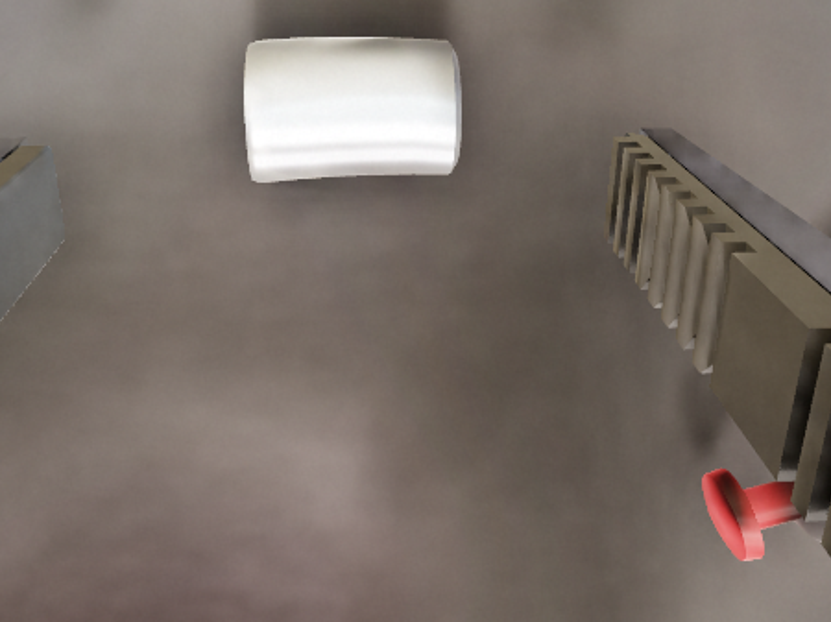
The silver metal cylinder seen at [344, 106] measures 0.7 in across.
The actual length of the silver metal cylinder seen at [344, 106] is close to 1.1 in.
